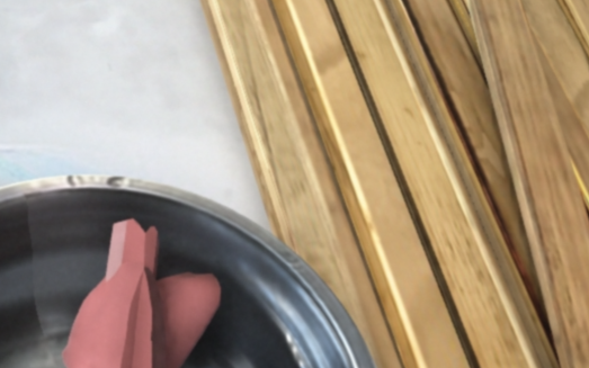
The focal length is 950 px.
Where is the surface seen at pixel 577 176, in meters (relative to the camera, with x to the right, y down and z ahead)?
(0.140, -0.004, 0.478)

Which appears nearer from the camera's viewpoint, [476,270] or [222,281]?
[222,281]

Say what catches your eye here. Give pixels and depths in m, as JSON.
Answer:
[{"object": "pink cloth", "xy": [112, 326], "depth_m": 0.313}, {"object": "wooden slat", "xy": [369, 34], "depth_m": 0.522}, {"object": "light brown wooden stick", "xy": [585, 360], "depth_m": 0.404}]

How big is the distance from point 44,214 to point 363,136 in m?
0.180

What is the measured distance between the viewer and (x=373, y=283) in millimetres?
422

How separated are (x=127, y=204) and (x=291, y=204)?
0.090 m

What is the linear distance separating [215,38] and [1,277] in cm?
19.0

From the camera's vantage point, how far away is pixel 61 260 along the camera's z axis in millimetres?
363

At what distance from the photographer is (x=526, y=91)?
0.497 metres

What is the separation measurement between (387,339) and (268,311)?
6.0 centimetres

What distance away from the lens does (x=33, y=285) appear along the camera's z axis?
0.362m

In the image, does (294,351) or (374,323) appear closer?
(294,351)

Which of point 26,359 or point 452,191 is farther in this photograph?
point 452,191

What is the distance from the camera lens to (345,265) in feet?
1.362

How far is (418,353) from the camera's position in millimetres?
406

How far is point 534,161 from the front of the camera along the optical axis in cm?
46.8

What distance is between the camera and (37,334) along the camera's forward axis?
365 millimetres

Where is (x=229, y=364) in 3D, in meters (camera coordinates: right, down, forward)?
(-0.026, 0.072, 0.380)
